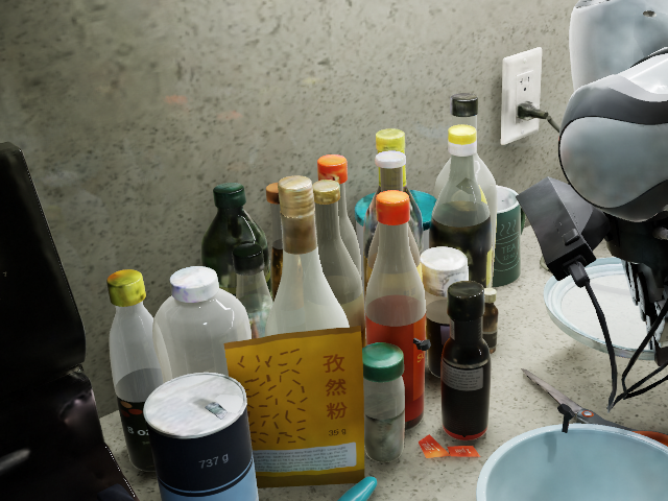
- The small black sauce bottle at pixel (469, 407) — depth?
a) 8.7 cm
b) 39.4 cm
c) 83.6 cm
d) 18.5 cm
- c)
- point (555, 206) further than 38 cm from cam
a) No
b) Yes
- b)
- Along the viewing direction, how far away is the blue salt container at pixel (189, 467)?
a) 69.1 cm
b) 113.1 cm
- a)
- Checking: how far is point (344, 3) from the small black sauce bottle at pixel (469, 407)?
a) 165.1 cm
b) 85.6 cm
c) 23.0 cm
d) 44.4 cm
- d)
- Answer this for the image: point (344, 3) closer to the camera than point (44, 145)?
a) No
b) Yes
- a)
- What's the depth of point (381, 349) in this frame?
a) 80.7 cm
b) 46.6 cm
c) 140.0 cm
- a)
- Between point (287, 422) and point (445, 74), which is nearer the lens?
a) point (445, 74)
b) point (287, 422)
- b)
